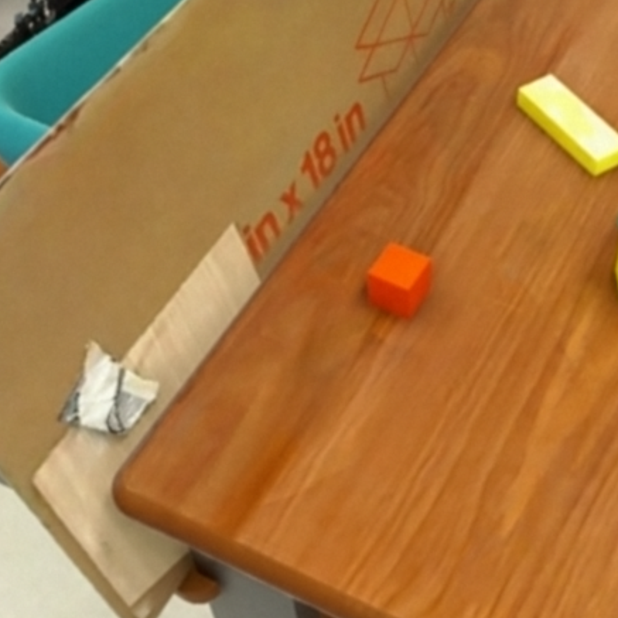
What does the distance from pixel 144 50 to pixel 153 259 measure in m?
0.118

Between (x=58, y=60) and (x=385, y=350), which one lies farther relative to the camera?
(x=58, y=60)

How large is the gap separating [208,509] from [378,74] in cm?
37.9

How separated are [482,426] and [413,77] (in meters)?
0.348

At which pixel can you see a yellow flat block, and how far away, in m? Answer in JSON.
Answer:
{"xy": [557, 99], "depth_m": 0.806}

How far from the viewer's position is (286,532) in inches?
24.11

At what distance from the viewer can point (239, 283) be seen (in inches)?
29.53

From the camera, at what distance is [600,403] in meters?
0.654

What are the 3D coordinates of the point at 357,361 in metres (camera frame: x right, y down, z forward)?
(0.030, 0.032, 0.686)

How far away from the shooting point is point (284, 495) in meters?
0.628

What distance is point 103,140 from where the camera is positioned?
2.065 feet

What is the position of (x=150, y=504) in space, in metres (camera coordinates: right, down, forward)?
(-0.090, 0.111, 0.631)

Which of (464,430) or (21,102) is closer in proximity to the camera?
(464,430)

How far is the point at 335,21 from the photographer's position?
79.2 centimetres

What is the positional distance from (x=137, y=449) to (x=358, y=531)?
0.465ft

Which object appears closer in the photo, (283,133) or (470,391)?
(470,391)

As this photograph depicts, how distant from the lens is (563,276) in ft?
2.360

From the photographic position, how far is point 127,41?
93.4 centimetres
